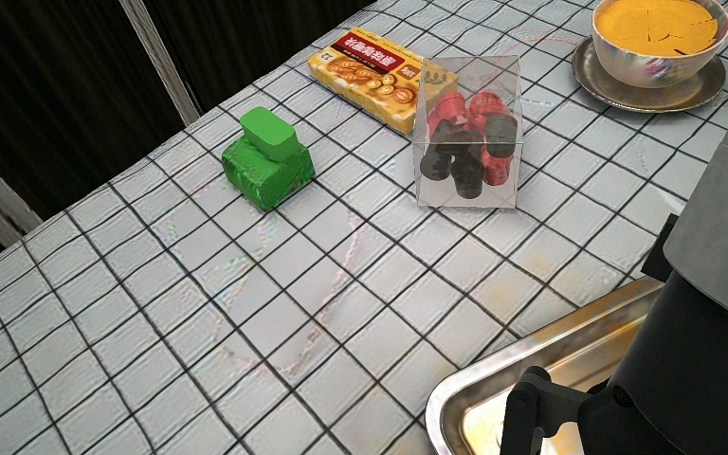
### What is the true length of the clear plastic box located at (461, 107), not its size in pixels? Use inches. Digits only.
5.2

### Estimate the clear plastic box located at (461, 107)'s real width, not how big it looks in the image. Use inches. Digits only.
3.3

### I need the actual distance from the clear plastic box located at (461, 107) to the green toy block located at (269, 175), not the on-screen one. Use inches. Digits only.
6.9

